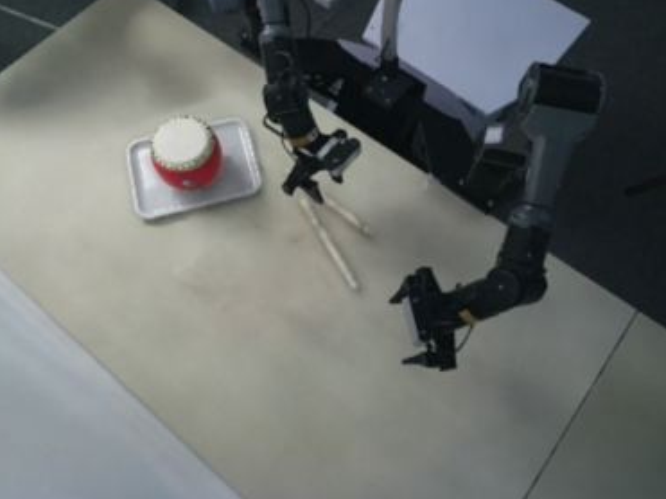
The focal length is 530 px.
Measured in 3D, the distance from the red drum seen at column 194, row 167 to pixel column 528, row 180 is 61.1 cm.
Pixel column 47, row 153 sits 113.1 cm from the camera.
The camera sees the red drum seen at column 194, row 167 at a depth of 101.2 cm.
